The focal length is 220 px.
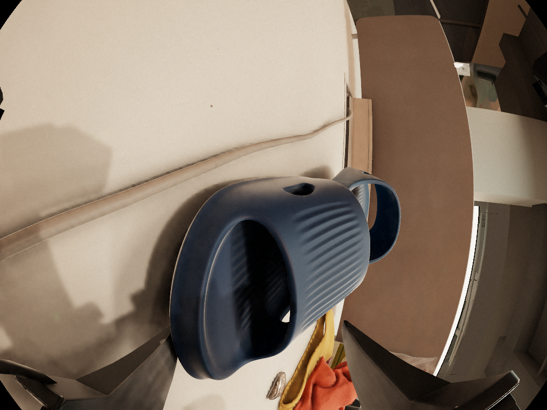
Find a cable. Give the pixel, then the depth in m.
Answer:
(36, 230), 0.041 m

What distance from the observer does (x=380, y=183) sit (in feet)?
0.717

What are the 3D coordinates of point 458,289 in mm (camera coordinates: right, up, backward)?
(467, -213, -402)

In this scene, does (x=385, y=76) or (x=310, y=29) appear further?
(x=385, y=76)

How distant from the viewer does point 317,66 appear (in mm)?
286

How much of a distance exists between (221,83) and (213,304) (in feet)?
0.429

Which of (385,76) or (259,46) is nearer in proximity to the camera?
(259,46)

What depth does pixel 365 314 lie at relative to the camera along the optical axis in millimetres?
519

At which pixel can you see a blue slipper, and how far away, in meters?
(318,228), 0.131 meters

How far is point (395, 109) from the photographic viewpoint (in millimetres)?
528

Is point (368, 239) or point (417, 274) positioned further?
point (417, 274)

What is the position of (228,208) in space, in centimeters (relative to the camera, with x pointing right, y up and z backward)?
(-2.1, -0.2, -10.5)

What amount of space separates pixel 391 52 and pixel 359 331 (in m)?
0.789

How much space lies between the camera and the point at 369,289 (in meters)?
0.523

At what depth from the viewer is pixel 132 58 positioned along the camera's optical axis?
0.243ft

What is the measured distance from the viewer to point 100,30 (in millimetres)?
55

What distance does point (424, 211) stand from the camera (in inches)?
18.69

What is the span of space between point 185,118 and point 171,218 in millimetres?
54

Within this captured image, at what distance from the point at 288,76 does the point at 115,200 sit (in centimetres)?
20.8
